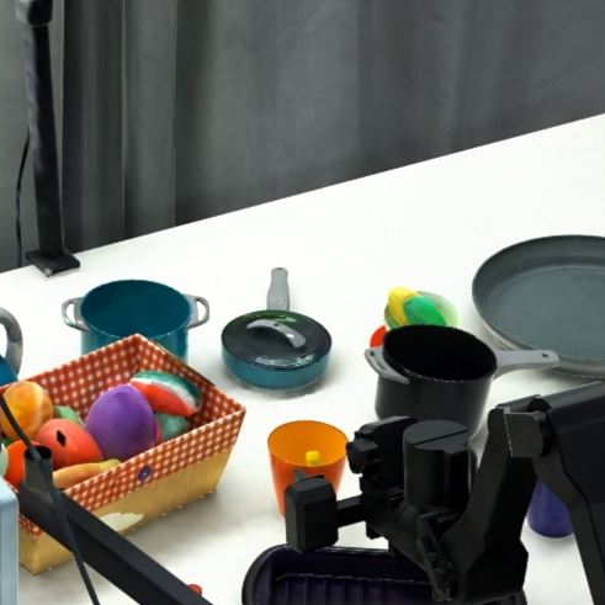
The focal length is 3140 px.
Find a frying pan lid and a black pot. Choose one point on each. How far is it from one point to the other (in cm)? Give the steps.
Frying pan lid: pixel (258, 329), depth ≈ 322.3 cm
Black pot: pixel (420, 388), depth ≈ 304.9 cm
Offset across the image ≈ 16.8 cm
Depth offset = 322.3 − 304.9 = 17.4 cm
Total distance = √(offset across the image² + depth offset²) = √(16.8² + 17.4²) = 24.2 cm
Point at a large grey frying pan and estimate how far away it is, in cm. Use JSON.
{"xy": [592, 284], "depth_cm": 336.2}
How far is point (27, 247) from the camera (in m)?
3.828
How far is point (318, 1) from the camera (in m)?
3.936
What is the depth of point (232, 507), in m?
3.006
